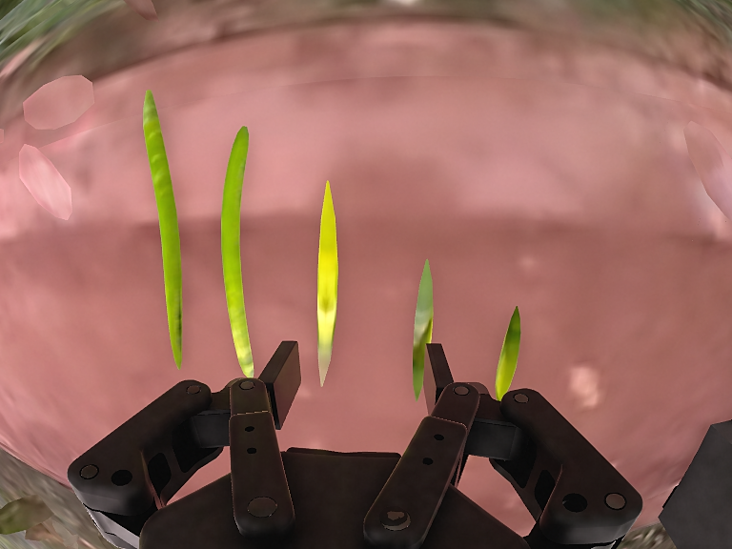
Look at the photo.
How far are the tips of the gripper jaws from the fallen leaf at column 709, row 154 (inches)? Digits only.
Answer:
11.1
What's the distance from the claw tips to the long green pepper at column 161, row 180 (inches)? Digits only.
Answer:
6.7
What planar move lines the claw up with the surface at column 423, row 273, no forward motion (inches)? Digits only. Count left and down as positive.
Answer:
-1.3, -1.0
Determine if the end effector, advanced 1.2 in along its pointing direction, would still be short of the surface at column 423, row 273. Reply YES or NO.
Answer:
YES
The surface at column 700, row 126: still ahead of the fingertips after they advance 5 in in the direction they face? Reply YES or NO.
Answer:
NO
After a 0.4 in push forward along its pointing axis, is the end effector still shy of the surface at column 678, row 515? Reply YES or NO.
Answer:
YES
Which side would I find the surface at column 678, row 515 on relative to my fingers, left or right?
Answer:
right
How much should the claw move across and up or down to aim at the surface at column 700, row 126 (inches)? Digits only. Count left and down as positive.
Answer:
-9.4, -5.4
